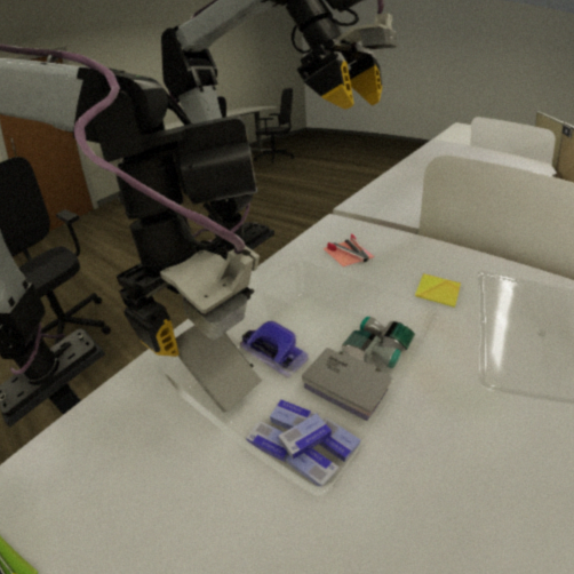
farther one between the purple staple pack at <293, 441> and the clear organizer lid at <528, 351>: The clear organizer lid
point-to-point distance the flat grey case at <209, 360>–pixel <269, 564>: 22.7cm
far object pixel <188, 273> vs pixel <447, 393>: Pixel <447, 393>
